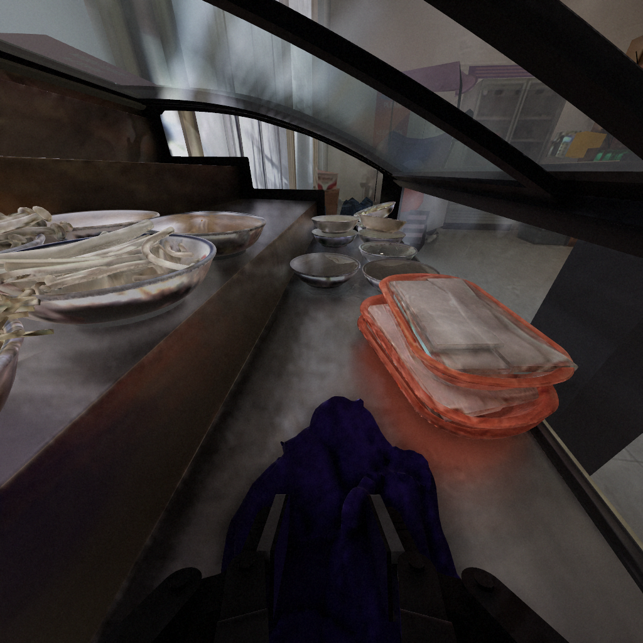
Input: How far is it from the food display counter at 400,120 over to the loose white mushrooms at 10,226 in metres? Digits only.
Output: 0.328
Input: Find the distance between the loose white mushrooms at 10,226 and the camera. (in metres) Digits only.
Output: 0.176
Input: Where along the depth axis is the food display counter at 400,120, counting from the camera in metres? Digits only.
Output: 0.221
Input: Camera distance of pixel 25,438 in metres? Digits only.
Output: 0.094
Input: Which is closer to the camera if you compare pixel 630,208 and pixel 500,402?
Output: pixel 630,208
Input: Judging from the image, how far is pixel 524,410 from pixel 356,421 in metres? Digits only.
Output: 0.134
